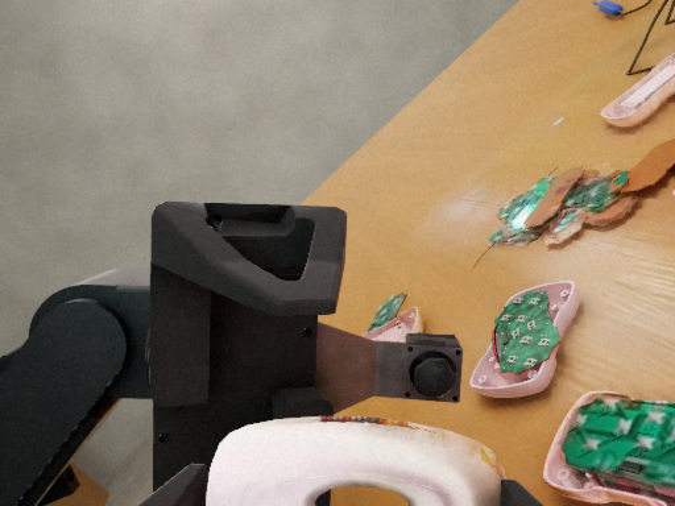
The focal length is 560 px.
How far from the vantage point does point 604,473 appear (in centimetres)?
24.3

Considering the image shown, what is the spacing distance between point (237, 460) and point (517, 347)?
27.7cm

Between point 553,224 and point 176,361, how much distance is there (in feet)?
1.141

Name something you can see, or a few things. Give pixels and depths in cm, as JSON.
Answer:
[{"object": "heaped board", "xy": [554, 229], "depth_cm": 44.4}, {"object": "green circuit board", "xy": [516, 322], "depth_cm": 36.4}]

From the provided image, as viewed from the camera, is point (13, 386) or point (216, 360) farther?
point (13, 386)

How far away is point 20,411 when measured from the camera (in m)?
0.271

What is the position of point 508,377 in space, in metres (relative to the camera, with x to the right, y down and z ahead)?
(0.105, 0.076, 0.346)

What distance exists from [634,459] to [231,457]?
0.651 feet

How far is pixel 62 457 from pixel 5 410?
0.119 ft

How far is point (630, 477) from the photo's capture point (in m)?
0.225

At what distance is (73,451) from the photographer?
28.2 cm

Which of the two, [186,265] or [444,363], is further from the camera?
[444,363]

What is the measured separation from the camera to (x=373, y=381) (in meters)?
0.254

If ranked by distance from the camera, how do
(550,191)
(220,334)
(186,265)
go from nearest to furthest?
(186,265)
(220,334)
(550,191)

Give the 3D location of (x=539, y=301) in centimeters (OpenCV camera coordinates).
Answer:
(13.0, 3.1, 36.3)

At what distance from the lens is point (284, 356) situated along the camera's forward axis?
233 mm

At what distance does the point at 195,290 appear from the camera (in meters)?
0.197

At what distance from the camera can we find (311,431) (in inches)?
3.88
